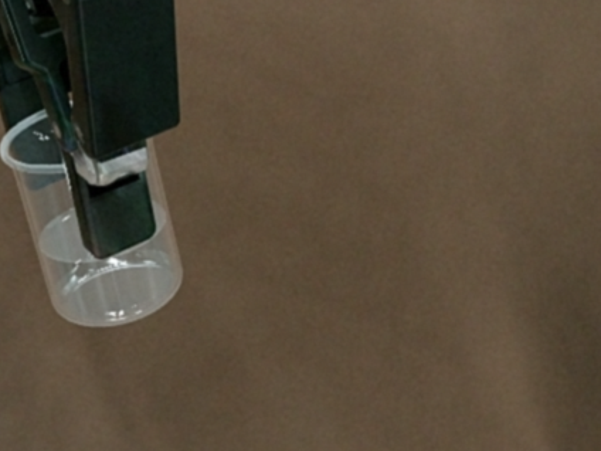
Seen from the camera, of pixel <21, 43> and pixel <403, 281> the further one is pixel <403, 281>.
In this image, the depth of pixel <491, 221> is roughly 27.2 inches.
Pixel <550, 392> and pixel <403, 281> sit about 3.5 inches from each other.
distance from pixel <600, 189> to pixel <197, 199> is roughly 8.1 inches
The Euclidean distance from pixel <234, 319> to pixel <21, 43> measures 10.7 inches.
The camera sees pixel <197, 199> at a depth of 25.5 inches.
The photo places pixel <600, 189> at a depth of 28.1 inches.
